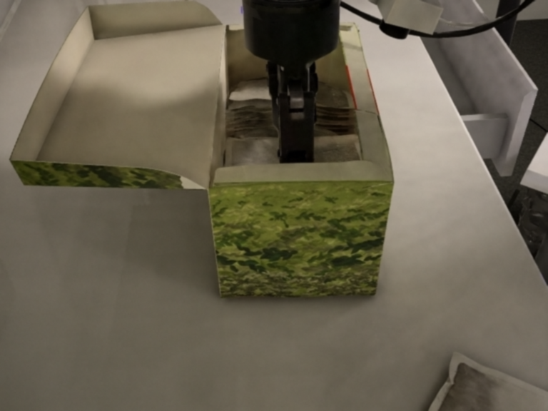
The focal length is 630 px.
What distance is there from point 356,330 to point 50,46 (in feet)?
1.96

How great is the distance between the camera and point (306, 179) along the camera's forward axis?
442 mm

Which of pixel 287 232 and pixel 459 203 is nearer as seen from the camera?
pixel 287 232

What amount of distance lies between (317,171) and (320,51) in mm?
93

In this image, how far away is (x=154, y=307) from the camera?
0.52m

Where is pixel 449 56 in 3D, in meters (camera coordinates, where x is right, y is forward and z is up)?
(0.325, 1.159, 0.275)

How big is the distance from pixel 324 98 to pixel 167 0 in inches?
17.01

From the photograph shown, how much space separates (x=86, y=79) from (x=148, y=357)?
0.816ft

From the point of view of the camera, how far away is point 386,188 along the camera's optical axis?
1.449 ft

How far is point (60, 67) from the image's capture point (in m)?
0.53

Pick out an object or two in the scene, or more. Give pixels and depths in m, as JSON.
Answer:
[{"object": "tea bag", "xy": [254, 86], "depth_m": 0.627}, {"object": "green tea box", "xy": [167, 72], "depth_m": 0.560}]

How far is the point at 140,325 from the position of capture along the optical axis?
50.4 centimetres

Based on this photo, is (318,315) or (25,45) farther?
(25,45)

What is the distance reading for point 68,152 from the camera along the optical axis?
46.8 centimetres

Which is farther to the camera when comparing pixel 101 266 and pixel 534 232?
pixel 534 232

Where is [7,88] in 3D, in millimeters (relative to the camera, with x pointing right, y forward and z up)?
(-328, 771, 143)

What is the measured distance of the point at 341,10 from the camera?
907 millimetres

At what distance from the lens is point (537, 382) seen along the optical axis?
1.506ft
